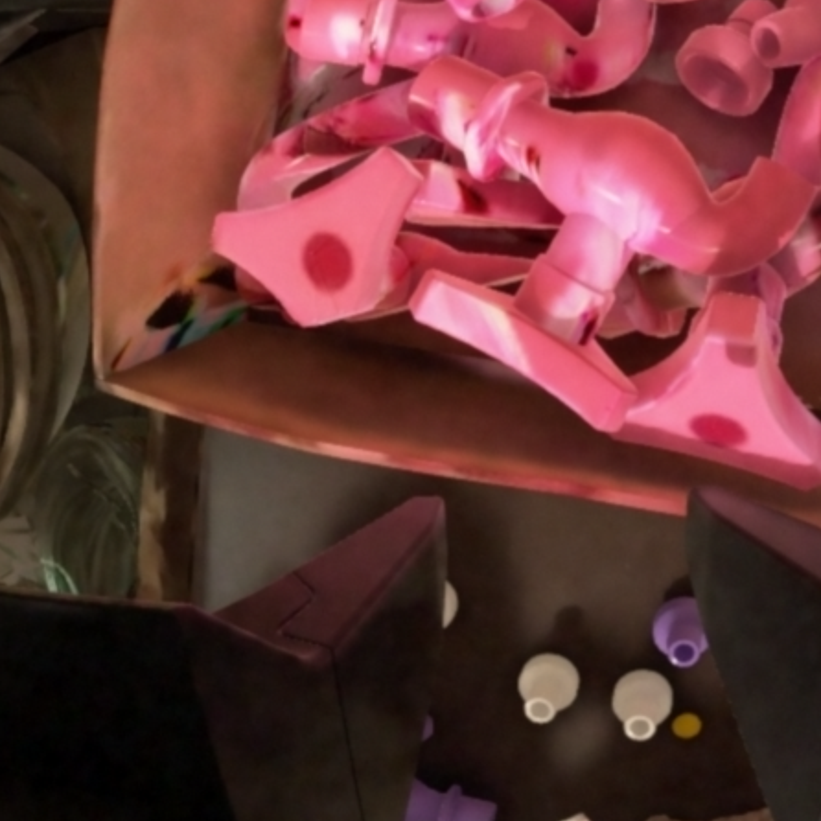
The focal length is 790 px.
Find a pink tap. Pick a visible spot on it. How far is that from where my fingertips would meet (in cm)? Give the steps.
Where the fingertips would meet: at (566, 529), depth ≈ 11.1 cm
Pink tap: at (635, 197), depth ≈ 15.2 cm
Ahead = object depth − fingertip depth = 15.2 − 11.1 = 4.1 cm
Right of the fingertips ≈ 1.7 cm
Down from the fingertips ≈ -5.5 cm
Total distance = √(ahead² + right² + down²) = √(4.1² + 1.7² + (-5.5)²) = 7.1 cm
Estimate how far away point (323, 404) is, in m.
0.188
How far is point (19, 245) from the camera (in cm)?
40.9
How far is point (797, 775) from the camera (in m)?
0.069
